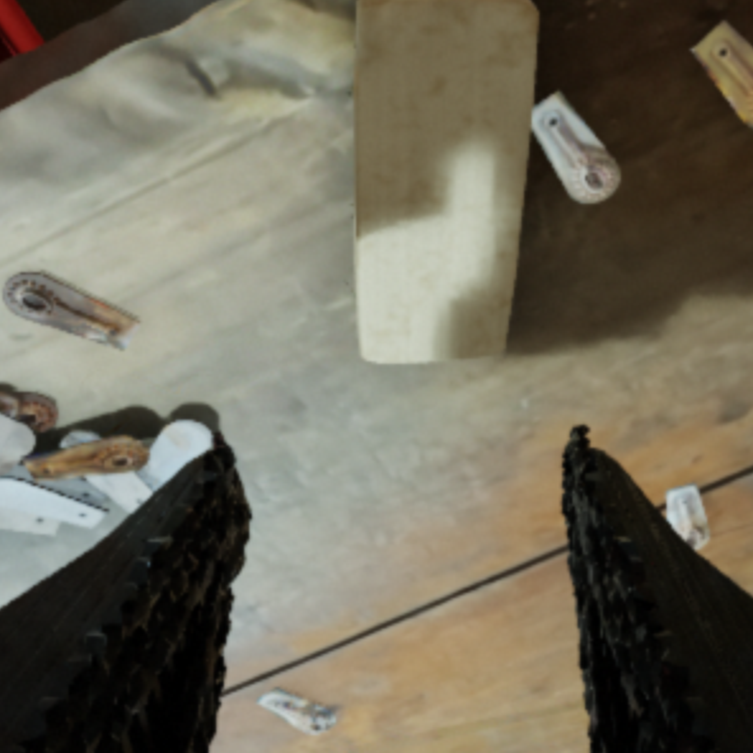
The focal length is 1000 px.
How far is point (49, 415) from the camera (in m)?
0.225
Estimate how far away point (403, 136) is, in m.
0.173
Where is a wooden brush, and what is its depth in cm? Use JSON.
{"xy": [456, 192], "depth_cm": 18.1}
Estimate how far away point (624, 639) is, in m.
0.105
